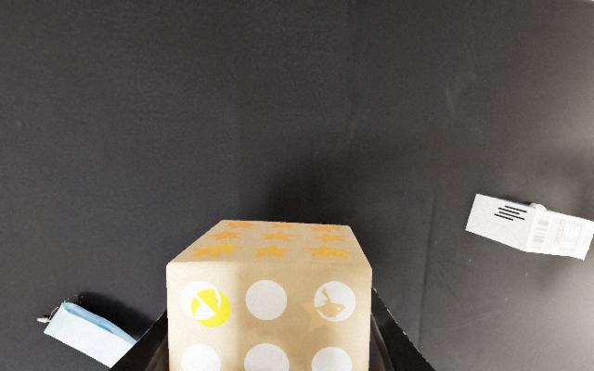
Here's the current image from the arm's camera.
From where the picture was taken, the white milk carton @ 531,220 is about 31 cm away.
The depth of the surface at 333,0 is 26 cm.
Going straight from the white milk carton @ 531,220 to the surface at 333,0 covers 26 cm.
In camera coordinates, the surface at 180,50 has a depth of 22 cm.
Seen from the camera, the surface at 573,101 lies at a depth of 40 cm.
